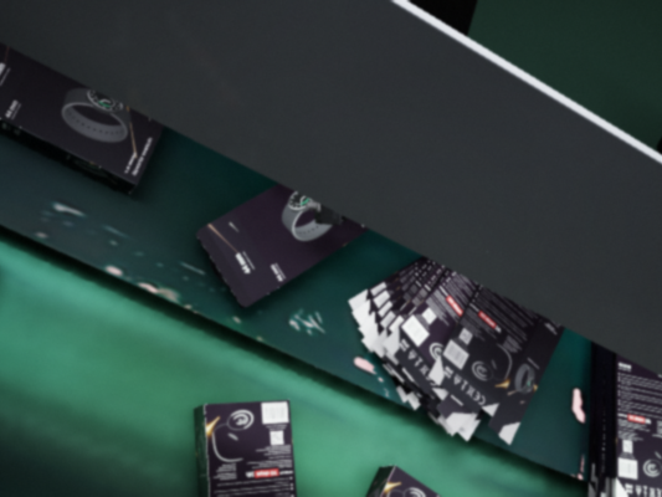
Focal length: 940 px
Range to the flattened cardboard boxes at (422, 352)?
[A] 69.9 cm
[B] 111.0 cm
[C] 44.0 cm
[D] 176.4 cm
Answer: B
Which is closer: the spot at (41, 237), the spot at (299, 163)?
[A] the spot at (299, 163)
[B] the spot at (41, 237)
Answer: A
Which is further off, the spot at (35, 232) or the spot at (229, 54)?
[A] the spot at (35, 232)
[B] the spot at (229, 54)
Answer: A
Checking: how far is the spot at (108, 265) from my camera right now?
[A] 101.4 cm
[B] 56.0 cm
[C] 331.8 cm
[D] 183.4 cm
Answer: A
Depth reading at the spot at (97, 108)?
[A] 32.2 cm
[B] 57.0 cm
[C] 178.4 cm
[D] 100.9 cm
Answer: D
